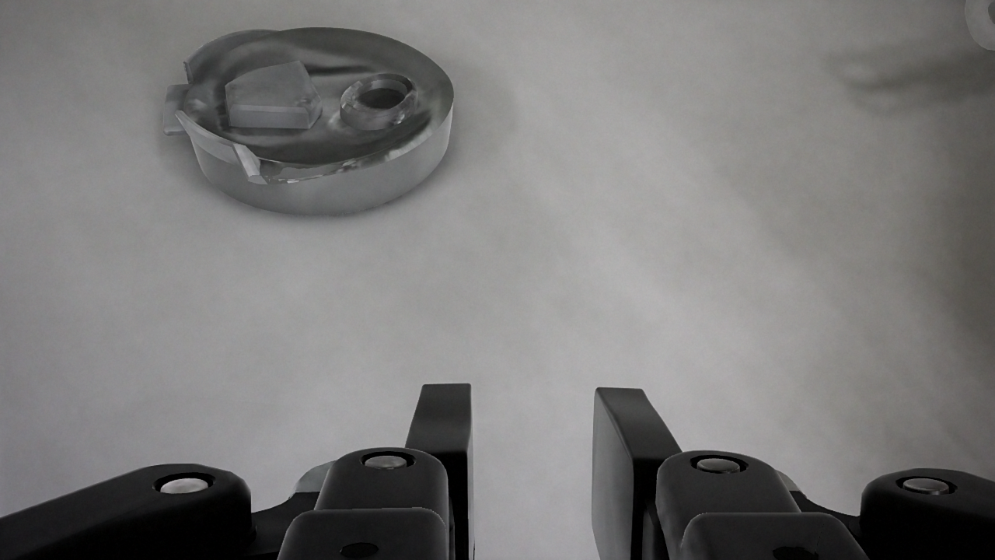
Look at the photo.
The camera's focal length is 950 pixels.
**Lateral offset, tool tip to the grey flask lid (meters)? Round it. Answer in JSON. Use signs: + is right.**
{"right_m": -0.06}

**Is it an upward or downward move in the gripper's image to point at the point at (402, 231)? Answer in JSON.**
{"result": "up"}

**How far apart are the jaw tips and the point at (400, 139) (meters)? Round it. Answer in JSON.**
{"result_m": 0.17}

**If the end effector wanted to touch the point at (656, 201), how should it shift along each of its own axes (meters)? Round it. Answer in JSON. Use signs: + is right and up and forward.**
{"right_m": 0.04, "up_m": 0.03, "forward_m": 0.16}

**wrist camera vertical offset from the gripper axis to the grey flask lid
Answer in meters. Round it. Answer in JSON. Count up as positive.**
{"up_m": 0.04}

